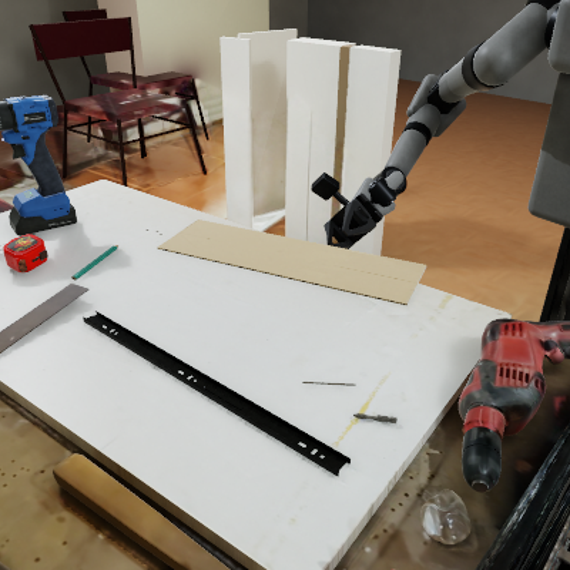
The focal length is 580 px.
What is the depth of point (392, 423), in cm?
65.4
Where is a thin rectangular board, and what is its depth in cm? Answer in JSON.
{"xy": [356, 275], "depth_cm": 94.5}
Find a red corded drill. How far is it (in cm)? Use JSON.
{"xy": [502, 385], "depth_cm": 64.7}
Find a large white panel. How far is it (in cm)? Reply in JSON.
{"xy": [329, 344], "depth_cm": 78.6}
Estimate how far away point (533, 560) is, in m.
0.488
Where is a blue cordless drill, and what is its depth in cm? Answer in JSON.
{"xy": [22, 124], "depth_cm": 100.1}
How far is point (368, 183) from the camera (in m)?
1.176
